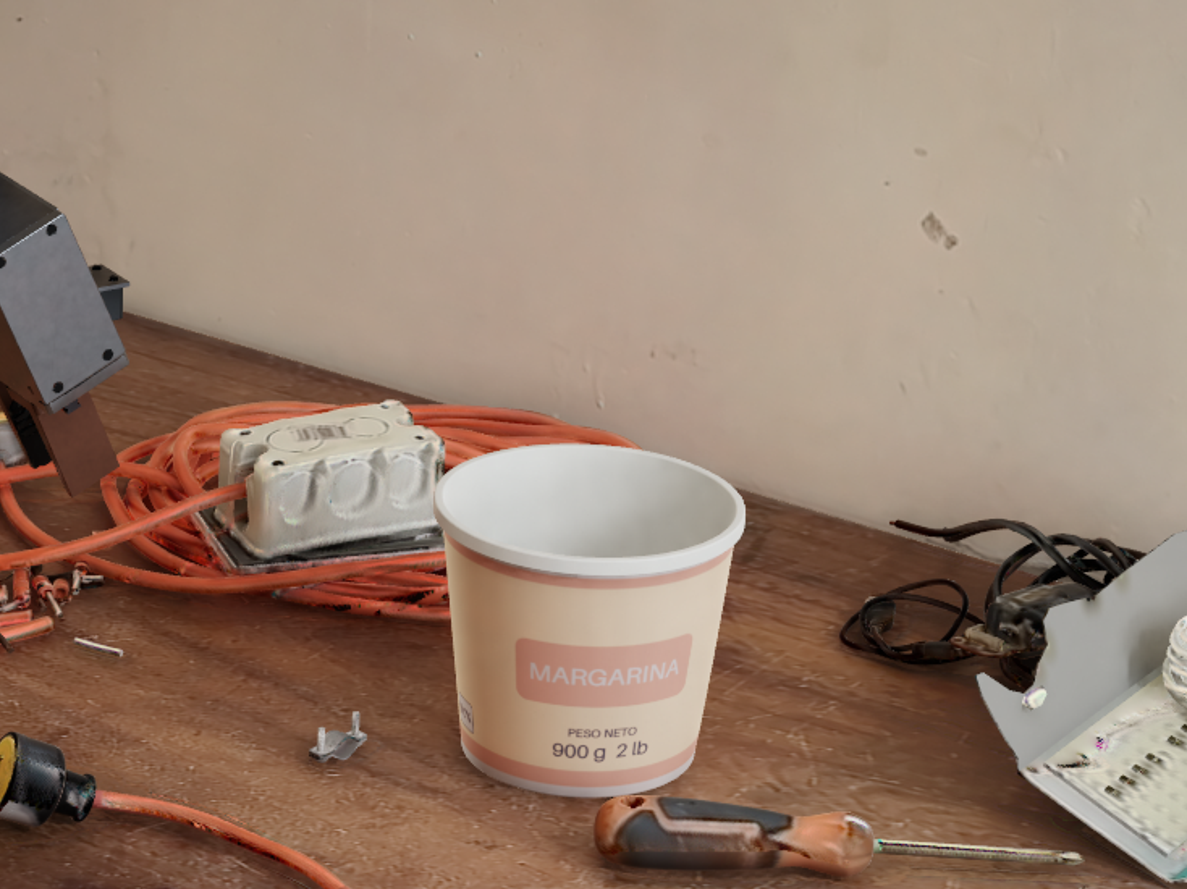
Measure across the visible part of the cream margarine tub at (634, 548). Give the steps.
True span ≈ 11.6 cm
Edge pixels: (451, 621), (719, 621)
Apparent span = 719 - 451 = 268 px
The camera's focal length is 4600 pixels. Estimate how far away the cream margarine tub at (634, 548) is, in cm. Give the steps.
Depth = focal length * true span / apparent span = 4600 * 11.6 / 268 = 199.1 cm
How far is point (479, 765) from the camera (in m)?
2.01
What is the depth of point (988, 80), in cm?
222.9
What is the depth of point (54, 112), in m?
2.57
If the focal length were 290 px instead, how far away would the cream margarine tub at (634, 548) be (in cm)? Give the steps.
Depth = focal length * true span / apparent span = 290 * 11.6 / 268 = 12.6 cm
